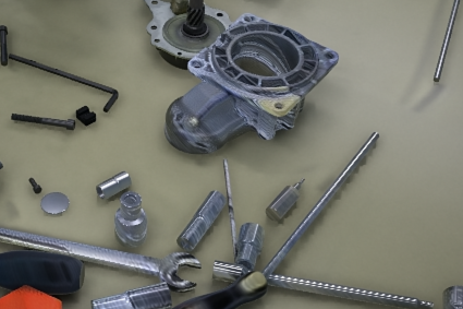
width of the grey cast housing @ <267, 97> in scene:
0.095 meters
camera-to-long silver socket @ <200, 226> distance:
0.657 meters
